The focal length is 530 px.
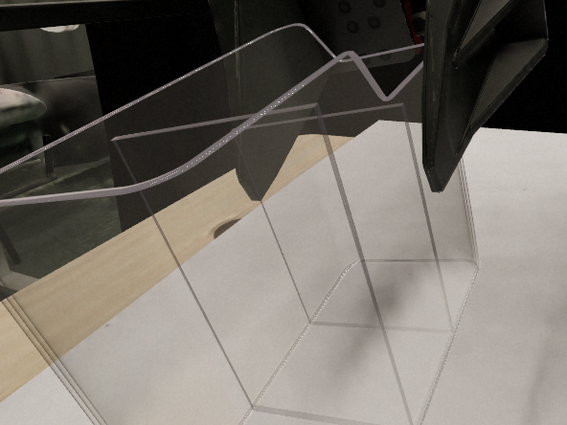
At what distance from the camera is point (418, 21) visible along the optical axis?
8.11 inches

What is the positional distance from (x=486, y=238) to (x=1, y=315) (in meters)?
0.273

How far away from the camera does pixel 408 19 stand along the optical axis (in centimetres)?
20.4

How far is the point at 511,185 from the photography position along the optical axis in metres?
0.373

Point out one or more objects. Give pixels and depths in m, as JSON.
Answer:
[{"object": "clear plastic divided organizer", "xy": [285, 381], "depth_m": 0.089}]

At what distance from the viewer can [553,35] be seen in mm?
1048

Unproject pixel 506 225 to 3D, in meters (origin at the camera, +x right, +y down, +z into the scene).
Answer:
(0.138, 0.008, 0.314)

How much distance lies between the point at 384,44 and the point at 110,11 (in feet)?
3.258

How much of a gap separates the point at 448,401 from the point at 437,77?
0.383 feet

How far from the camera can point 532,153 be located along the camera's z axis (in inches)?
17.12

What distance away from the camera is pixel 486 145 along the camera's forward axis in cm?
46.3

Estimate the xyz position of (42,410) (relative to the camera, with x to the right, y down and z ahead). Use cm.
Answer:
(-8.7, 7.4, 20.8)

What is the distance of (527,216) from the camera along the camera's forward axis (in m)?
0.323

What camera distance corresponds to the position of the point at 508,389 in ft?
0.618
